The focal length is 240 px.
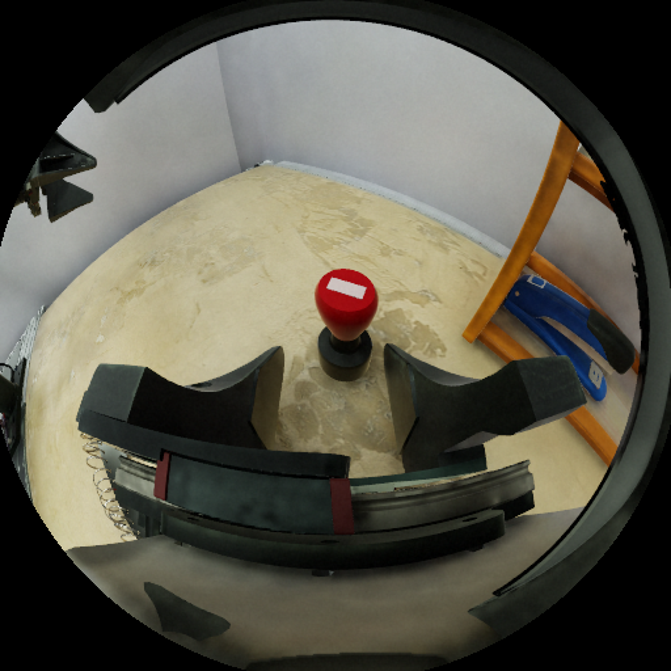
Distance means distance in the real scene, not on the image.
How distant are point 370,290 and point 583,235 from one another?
0.30m

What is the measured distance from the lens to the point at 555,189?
0.06 m

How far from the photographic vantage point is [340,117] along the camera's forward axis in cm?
30.1

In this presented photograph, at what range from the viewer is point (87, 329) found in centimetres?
20.8

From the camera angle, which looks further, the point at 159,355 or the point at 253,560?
the point at 159,355

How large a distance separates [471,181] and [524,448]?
31.6 cm

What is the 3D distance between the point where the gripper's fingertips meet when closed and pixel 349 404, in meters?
0.05

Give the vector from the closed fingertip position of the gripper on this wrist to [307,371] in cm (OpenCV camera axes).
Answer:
(-1.9, 2.2, 2.8)

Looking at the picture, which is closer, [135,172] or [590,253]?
[590,253]

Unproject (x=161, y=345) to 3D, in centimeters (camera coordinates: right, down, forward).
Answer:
(-16.8, 0.9, 18.8)

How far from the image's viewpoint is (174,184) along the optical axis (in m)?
0.40

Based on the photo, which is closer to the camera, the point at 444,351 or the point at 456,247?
the point at 444,351

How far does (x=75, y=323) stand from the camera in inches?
8.60

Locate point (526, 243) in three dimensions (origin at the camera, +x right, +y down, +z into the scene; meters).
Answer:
(0.103, -0.050, 0.094)

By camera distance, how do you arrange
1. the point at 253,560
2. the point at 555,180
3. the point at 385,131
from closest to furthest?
the point at 253,560
the point at 555,180
the point at 385,131

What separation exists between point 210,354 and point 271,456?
18.2cm

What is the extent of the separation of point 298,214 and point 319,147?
0.774 feet

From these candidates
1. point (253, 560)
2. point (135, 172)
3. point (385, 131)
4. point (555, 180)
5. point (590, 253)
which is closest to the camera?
point (253, 560)

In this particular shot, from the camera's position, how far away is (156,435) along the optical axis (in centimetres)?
2.8

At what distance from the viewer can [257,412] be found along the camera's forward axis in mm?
97

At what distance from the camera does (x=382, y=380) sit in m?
0.17

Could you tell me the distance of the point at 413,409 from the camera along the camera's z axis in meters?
0.09

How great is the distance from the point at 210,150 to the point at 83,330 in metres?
0.49

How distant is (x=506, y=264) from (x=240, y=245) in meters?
0.28

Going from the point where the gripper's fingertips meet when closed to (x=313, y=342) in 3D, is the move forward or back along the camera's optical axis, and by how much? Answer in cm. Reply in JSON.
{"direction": "forward", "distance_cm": 4.1}

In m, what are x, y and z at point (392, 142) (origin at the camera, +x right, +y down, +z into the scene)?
(0.089, -0.301, 0.279)

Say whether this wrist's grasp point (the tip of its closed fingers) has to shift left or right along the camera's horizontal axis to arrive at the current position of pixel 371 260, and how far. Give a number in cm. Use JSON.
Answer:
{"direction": "right", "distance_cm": 3.9}
